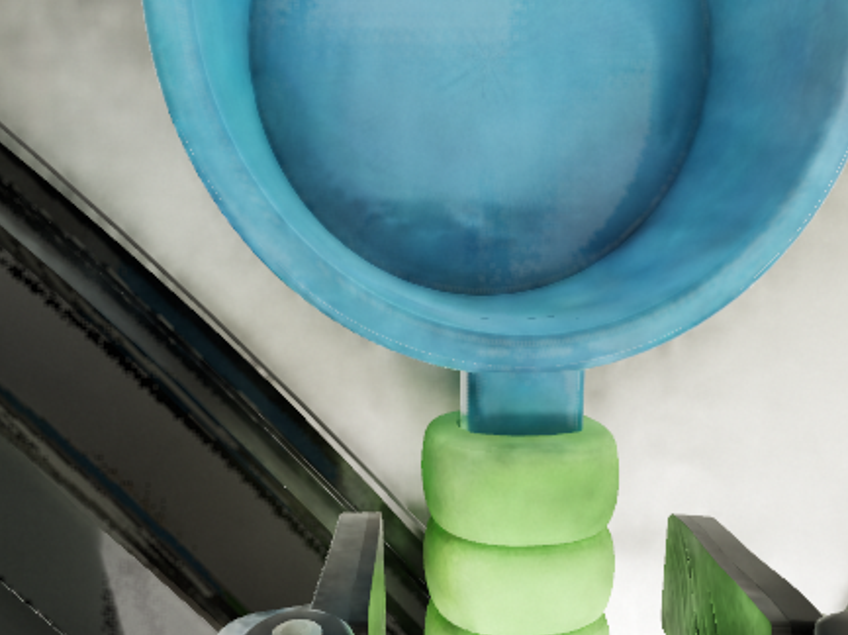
<question>How far is the blue container located at (382, 79) from the end effector fingertips in cm? Digits only.</question>
<answer>10.0</answer>
<question>Along the approach direction, how far is the surface at (275, 555) past the fingertips in cm? Digits only.</question>
<answer>1.6</answer>
<question>Give me the side offset to the surface at (275, 555), measured from the fingertips. Report lengths in cm.</question>
<answer>left 4.7</answer>
